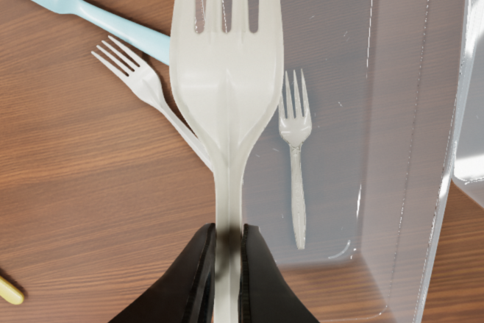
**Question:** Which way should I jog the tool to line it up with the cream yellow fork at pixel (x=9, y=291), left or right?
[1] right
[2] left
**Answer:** [2] left

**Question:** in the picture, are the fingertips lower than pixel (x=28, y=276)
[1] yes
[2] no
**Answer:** [2] no

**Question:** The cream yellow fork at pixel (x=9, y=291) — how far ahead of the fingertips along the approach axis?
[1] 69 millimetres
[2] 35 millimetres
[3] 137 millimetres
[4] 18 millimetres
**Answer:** [3] 137 millimetres

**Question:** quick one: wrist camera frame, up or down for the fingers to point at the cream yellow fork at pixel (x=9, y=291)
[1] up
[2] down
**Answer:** [2] down

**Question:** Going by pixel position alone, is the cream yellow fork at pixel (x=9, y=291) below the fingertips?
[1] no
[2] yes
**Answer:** [2] yes

